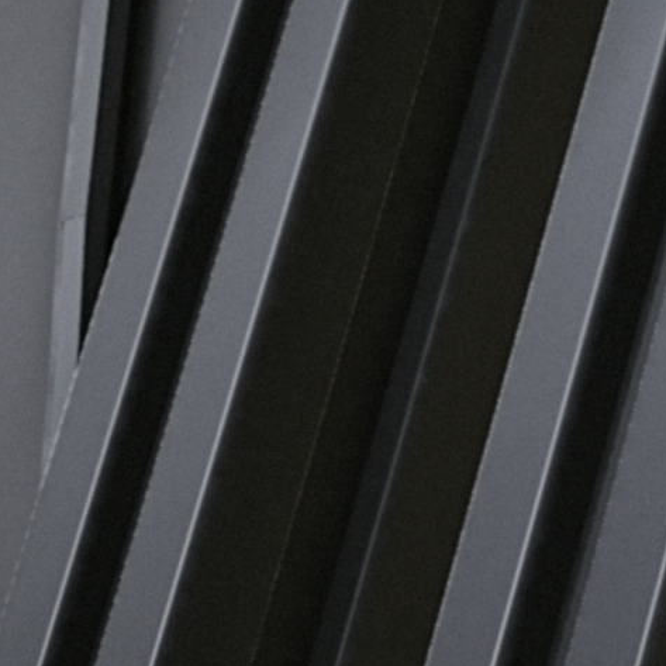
Give the depth of the surface at (x=420, y=363) relative to the camera. Use millimetres. Return JSON.
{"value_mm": 510}
i need the depth for the surface at (x=120, y=427)
Use millimetres. Return JSON.
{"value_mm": 511}
Estimate the distance from the camera to the surface at (x=496, y=287). Use millimetres. Return JSON.
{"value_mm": 515}
Depth reading at the surface at (x=501, y=345) in millimetres? Return JSON.
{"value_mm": 515}
